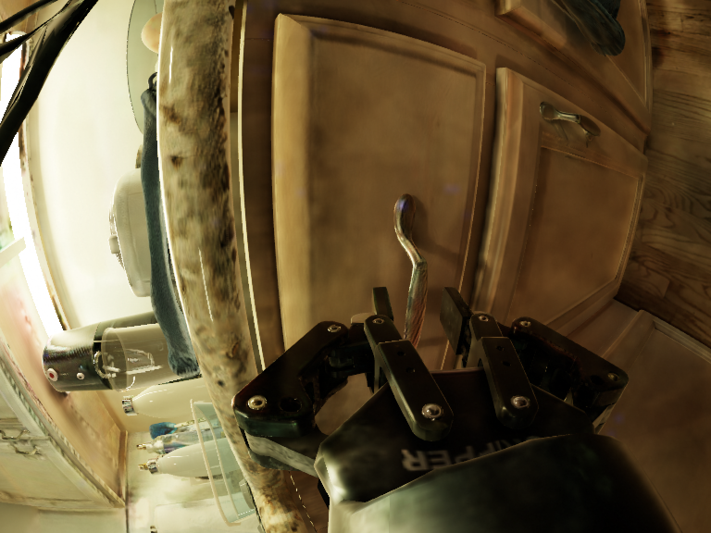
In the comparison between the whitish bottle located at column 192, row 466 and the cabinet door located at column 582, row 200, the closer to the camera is the cabinet door.
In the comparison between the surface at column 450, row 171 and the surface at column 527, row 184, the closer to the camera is the surface at column 450, row 171.
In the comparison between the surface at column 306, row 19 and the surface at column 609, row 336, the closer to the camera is the surface at column 306, row 19.
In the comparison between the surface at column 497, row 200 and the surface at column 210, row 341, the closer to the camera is the surface at column 210, row 341.
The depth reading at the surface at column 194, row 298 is 4.6 inches.
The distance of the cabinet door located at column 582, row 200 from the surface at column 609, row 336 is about 12.8 inches.
